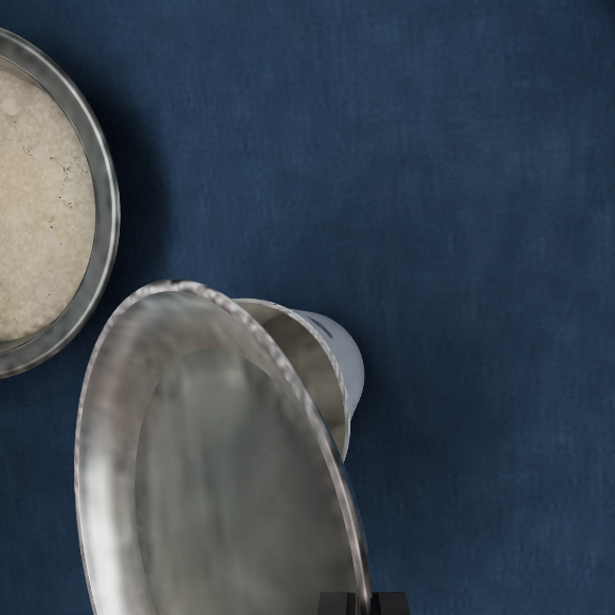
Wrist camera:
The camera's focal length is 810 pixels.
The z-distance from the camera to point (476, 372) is 32 centimetres.
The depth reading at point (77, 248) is 33 centimetres.
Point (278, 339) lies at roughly 33 centimetres from the camera.
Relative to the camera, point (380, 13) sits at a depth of 31 centimetres.
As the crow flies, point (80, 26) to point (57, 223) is 8 centimetres.
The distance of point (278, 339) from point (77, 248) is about 9 centimetres.
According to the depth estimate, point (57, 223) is 33 centimetres from the camera.
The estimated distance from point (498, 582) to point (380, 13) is 23 centimetres.
